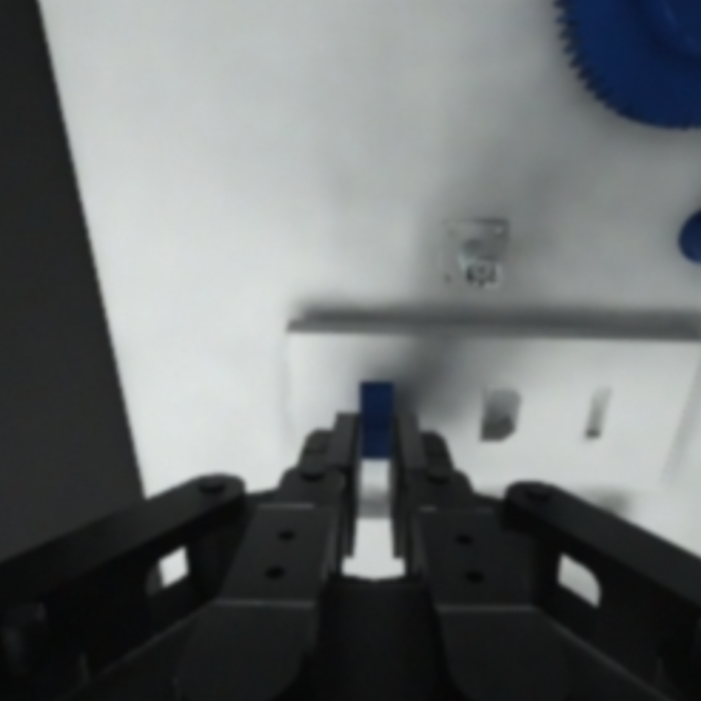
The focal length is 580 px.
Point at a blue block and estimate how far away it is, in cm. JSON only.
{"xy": [383, 394], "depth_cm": 16.0}
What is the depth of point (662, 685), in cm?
7.7
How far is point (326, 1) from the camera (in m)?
0.127
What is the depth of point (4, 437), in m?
0.189
